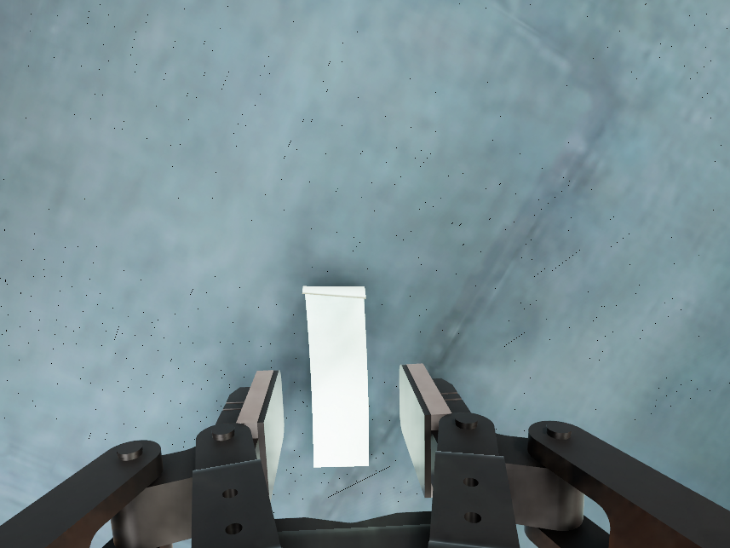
### Between point (307, 473) and point (409, 22), which is at greater depth? Reply in plain English.
Point (307, 473) is the farther one.

### Which object has the greater depth, point (717, 486) or point (213, 458)? Reply in plain English.
Farther: point (717, 486)

### What distance separates point (23, 225) from the camera? Reply in plain English.
Depth: 15.5 centimeters.

### depth from camera for point (463, 274)
Reply in plain English.
I'd say 16.9 centimeters.

### How much distance separates the camera from point (318, 416)? Reply in plain English.
Depth: 17.1 centimeters.

### How distant is point (409, 22) from point (307, 473)? Reply in plain English.
The distance is about 15.0 centimeters.

